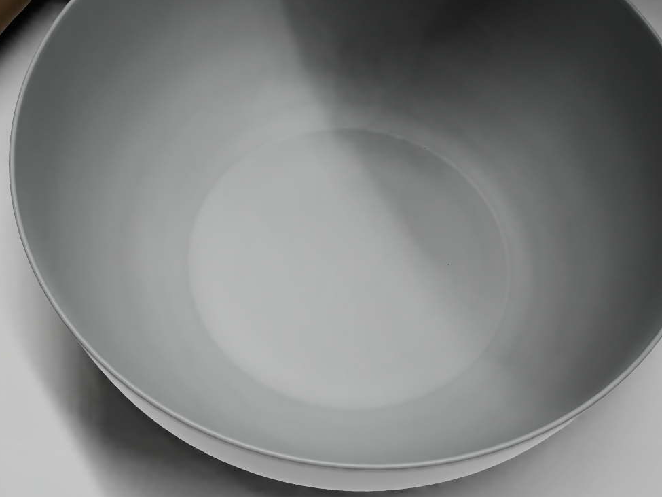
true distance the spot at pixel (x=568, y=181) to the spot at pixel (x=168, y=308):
11.9 cm.
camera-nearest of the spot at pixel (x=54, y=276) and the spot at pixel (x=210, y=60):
The spot at pixel (x=54, y=276).
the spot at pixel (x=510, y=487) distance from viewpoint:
33.9 cm.
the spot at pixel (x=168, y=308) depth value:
35.1 cm.
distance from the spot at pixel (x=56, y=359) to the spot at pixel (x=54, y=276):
4.4 cm.
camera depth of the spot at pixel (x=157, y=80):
36.7 cm.
